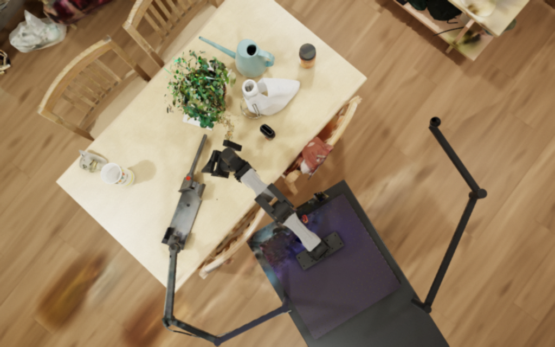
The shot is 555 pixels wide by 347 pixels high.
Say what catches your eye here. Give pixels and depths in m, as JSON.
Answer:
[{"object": "white container", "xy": [109, 173], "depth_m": 2.134}, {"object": "green plant", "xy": [199, 95], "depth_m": 2.157}, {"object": "wrapper", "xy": [94, 164], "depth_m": 2.212}, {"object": "teal watering can", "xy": [246, 46], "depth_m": 2.094}, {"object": "red cloth", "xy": [314, 148], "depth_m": 2.066}]

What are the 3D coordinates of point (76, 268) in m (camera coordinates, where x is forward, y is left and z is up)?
(2.921, 1.204, -0.566)

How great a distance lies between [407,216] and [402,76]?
2.789 ft

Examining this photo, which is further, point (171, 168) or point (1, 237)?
point (1, 237)

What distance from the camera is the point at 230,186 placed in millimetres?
2194

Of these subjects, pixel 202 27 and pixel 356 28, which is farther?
pixel 356 28

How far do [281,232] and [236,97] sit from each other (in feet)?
2.15

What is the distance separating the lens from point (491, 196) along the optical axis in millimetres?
2854

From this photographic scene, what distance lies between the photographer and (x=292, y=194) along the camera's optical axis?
2.91 metres

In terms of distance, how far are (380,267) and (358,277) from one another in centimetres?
9.9

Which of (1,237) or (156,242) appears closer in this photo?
(156,242)

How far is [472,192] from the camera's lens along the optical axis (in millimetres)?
1861

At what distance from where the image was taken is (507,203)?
2.84 m

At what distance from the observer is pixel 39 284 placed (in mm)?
2920

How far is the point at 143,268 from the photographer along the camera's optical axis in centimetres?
290.1

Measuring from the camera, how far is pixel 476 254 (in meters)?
2.82

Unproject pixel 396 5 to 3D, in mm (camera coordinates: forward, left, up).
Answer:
(3025, -737, 1039)

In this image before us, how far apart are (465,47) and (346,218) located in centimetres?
143.9
